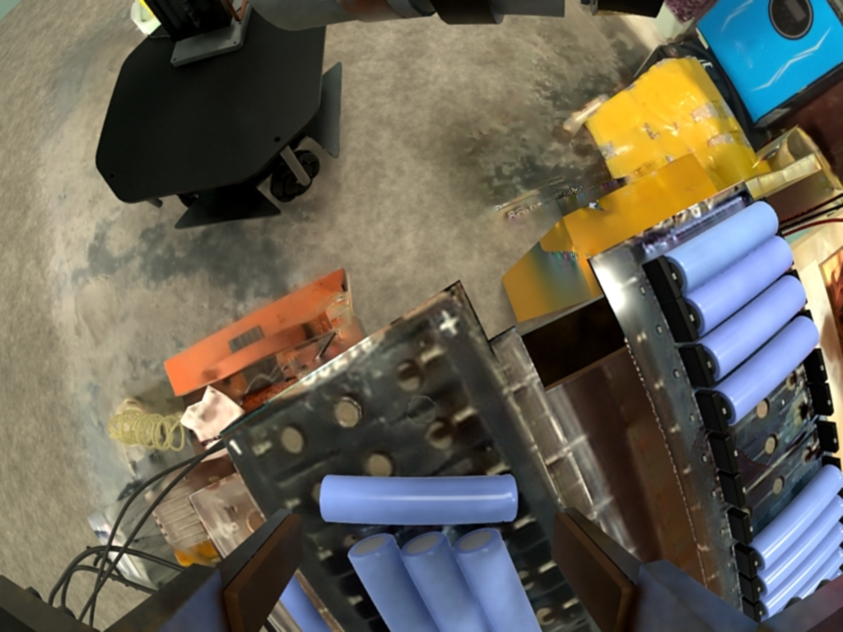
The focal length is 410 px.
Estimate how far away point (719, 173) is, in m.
0.616
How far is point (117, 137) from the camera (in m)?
0.633
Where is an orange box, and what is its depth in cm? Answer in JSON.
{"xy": [215, 355], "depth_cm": 60.8}
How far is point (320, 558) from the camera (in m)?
0.140
